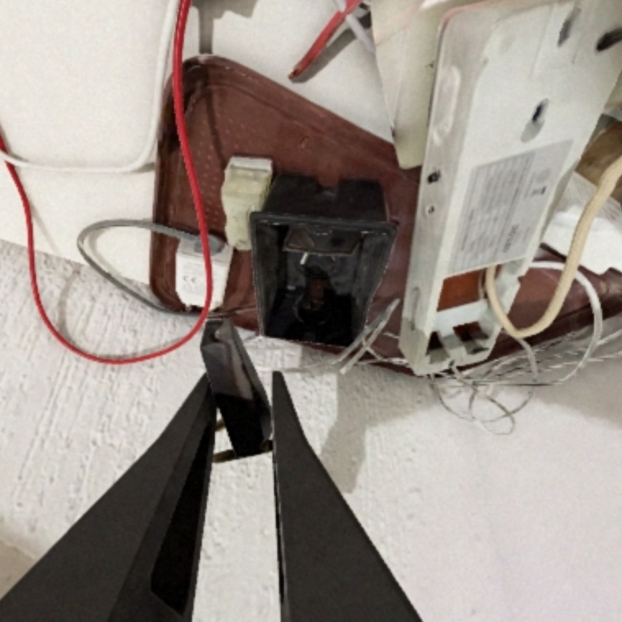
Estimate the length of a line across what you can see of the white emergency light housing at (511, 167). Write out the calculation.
True size ~ 5.7 cm
Edge pixels: (426, 128), (564, 191)
Size in pixels = sqrt((564 - 426)**2 + (191 - 128)**2) = 152 px
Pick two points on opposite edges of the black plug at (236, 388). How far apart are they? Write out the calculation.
True size ~ 4.8 cm
Edge pixels: (227, 317), (245, 457)
Size in pixels = sqrt((245 - 227)**2 + (457 - 317)**2) = 141 px
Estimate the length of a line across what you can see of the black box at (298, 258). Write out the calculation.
True size ~ 6.6 cm
Edge pixels: (251, 255), (387, 266)
Size in pixels = sqrt((387 - 251)**2 + (266 - 255)**2) = 136 px
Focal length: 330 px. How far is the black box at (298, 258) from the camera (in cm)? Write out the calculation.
Depth = focal length * true size / size in pixels = 330 * 6.6 / 136 = 16.0 cm
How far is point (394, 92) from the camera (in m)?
0.125
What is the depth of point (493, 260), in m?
0.144
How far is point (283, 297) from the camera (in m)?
0.239
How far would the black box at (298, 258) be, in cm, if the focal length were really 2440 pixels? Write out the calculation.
Depth = focal length * true size / size in pixels = 2440 * 6.6 / 136 = 118.4 cm
